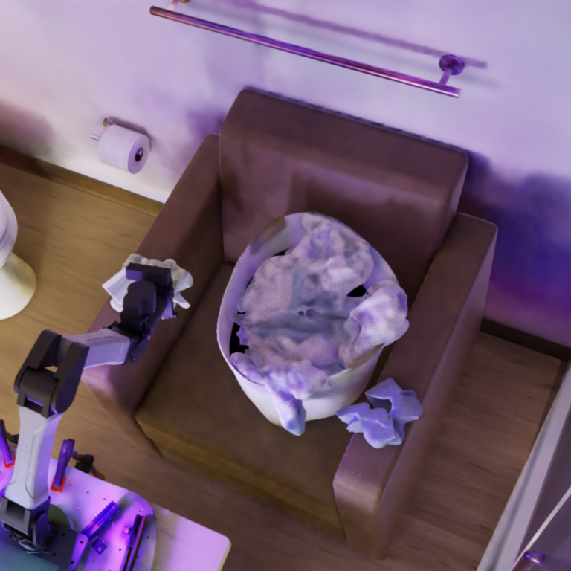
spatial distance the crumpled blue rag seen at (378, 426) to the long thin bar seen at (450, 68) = 0.71 metres
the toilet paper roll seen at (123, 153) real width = 0.15 metres
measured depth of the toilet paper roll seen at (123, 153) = 2.49 metres
